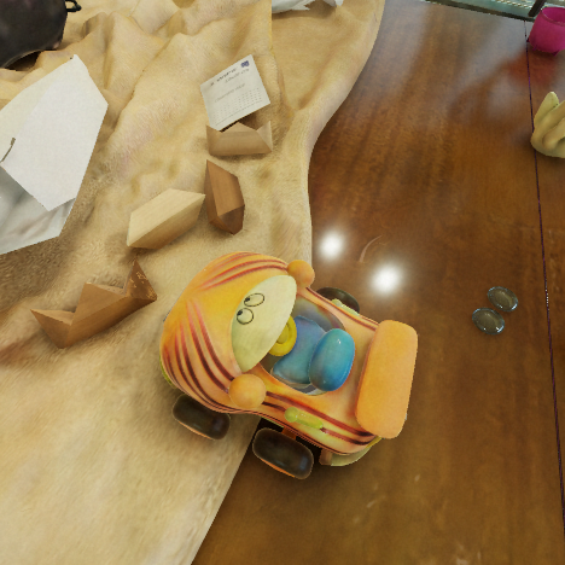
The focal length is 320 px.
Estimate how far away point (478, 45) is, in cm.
42.5
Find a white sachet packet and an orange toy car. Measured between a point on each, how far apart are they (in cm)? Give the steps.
White sachet packet: pixel (238, 88), depth ≈ 29.6 cm
Orange toy car: pixel (263, 315), depth ≈ 13.0 cm
Gap across the image ≈ 19.3 cm
Depth gap = 29.6 - 13.0 = 16.6 cm
Straight-line distance = √(gap across the image² + depth gap²) = √(19.3² + 16.6²) = 25.5 cm
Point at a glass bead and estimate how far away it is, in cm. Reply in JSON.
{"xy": [504, 298], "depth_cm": 21.0}
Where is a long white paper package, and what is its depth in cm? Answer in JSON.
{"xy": [7, 194], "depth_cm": 20.7}
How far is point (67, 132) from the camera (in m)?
0.21
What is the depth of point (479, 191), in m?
0.28
